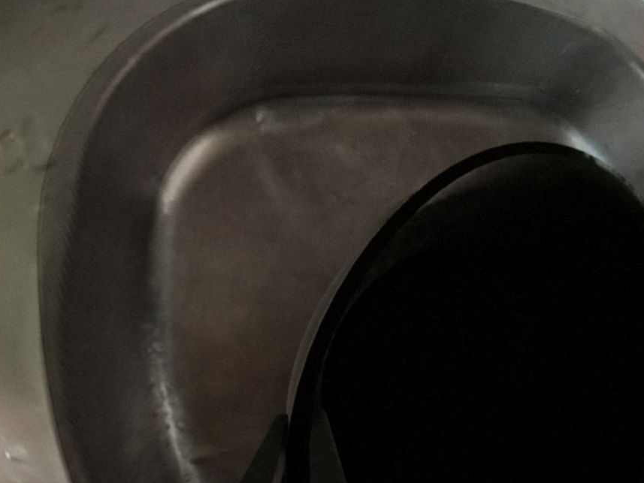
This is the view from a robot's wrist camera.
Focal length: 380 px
Q1. Point (421, 276) or point (509, 93): which one is nearer the camera? Answer in a sentence.
A1. For point (421, 276) versus point (509, 93), closer to the camera is point (421, 276).

Q2. How far does point (597, 451) sit from point (317, 170)? Answer in a sentence.
A2. Taking depth into account, point (317, 170) and point (597, 451) are 0.244 metres apart.

Q3. I'd like the distance from the camera to point (224, 86). Tell me briefly.
A3. The image puts point (224, 86) at a depth of 0.197 metres.

Q4. Would point (452, 466) be more than 0.45 metres from the camera in this shot? Return a boolean.
A4. False

Q5. what depth is point (597, 451) at
Tell me briefly.
A5. Point (597, 451) sits 0.153 metres from the camera.

